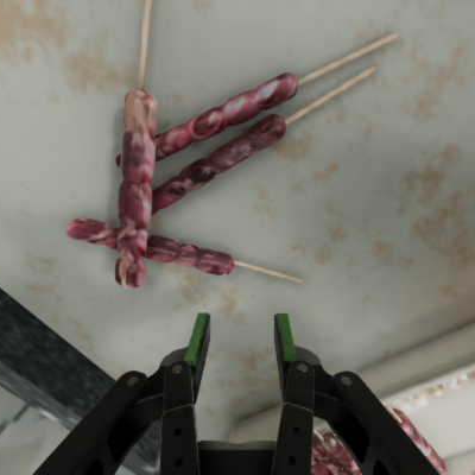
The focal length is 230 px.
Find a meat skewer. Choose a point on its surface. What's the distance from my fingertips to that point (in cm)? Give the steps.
Where the fingertips would meet: pixel (242, 326), depth ≈ 15.8 cm
Meat skewer: pixel (140, 198), depth ≈ 16.8 cm
Forward = object depth - fingertip depth = 16.8 - 15.8 = 1.0 cm
Right of the fingertips ≈ -7.4 cm
Down from the fingertips ≈ -8.7 cm
Straight-line distance = sqrt(forward^2 + right^2 + down^2) = sqrt(1.0^2 + (-7.4)^2 + (-8.7)^2) = 11.5 cm
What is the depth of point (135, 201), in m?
0.167
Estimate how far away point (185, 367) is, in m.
0.111
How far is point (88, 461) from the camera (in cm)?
8.1
